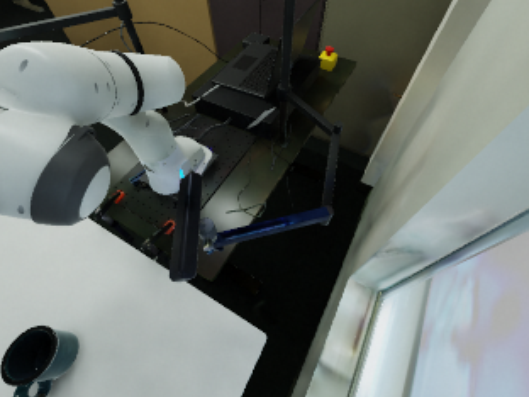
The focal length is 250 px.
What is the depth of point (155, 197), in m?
0.811
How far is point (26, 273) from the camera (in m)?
0.709
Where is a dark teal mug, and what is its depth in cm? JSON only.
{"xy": [38, 352], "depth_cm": 59.1}
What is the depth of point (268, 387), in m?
1.214
